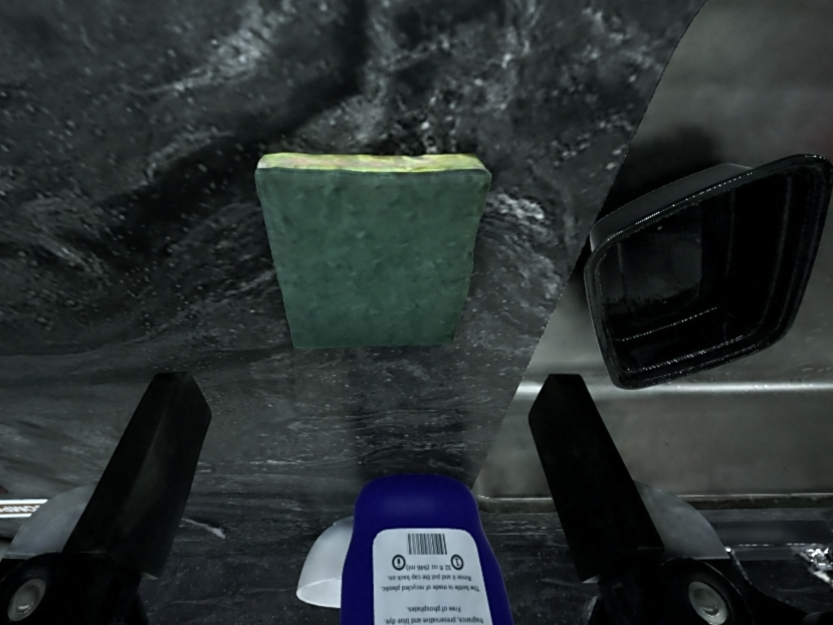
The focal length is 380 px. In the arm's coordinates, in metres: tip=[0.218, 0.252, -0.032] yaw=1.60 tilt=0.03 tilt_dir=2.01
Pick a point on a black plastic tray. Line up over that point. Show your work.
Black plastic tray: pixel (688, 287)
Where the gripper would land: (367, 272)
Error right in the picture: about 0.306 m
Error up in the picture: about -0.145 m
Picture right, in the arm's axes = (cos(yaw), sin(yaw)) = (cos(1.60), sin(1.60)) = (-0.029, 1.000)
Picture up, in the arm's axes = (-sin(yaw), cos(yaw)) = (-1.000, -0.029)
Move = error right * picture right + error up * picture up = 0.306 * (-0.029, 1.000) + (-0.145) * (-1.000, -0.029) = (0.136, 0.310) m
Goal = tip + move = (0.218, 0.252) + (0.136, 0.310) = (0.354, 0.562) m
Distance to move = sqrt(0.136^2 + 0.310^2) = 0.339 m
Lined up to begin with (within 0.02 m)? 0.339 >= 0.02, so no
